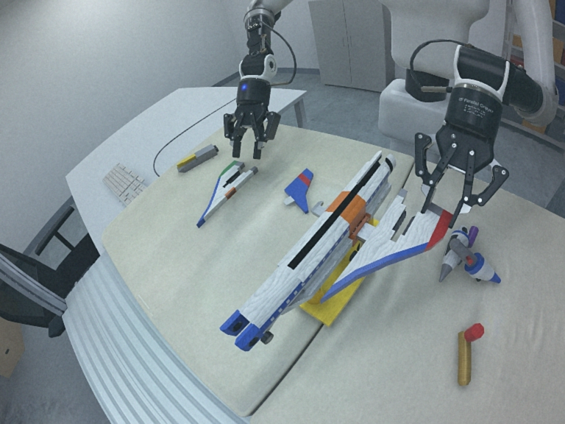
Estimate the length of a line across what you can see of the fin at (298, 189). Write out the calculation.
Physical span ≈ 4.8 cm
Edge pixels: (285, 188), (307, 191)
Apparent span = sqrt((307 - 285)^2 + (191 - 188)^2) = 22 px
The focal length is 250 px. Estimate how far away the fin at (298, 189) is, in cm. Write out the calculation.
Depth = focal length * physical span / apparent span = 250 * 4.8 / 22 = 54.5 cm
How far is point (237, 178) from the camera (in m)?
0.57
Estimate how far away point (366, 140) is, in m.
2.07
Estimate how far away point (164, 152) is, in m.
1.07
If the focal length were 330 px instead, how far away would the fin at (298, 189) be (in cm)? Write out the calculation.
Depth = focal length * physical span / apparent span = 330 * 4.8 / 22 = 72.0 cm
